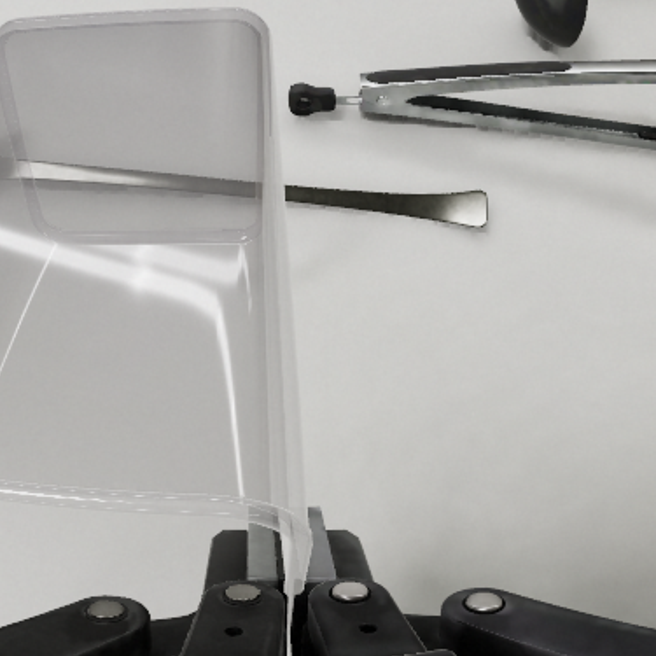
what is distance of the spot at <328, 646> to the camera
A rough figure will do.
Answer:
approx. 7 cm
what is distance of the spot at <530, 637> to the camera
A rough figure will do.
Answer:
approx. 7 cm
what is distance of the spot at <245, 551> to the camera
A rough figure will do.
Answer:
approx. 11 cm
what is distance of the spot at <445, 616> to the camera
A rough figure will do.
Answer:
approx. 8 cm
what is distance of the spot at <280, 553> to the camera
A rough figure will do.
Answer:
approx. 10 cm
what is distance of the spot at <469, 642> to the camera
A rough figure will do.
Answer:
approx. 8 cm
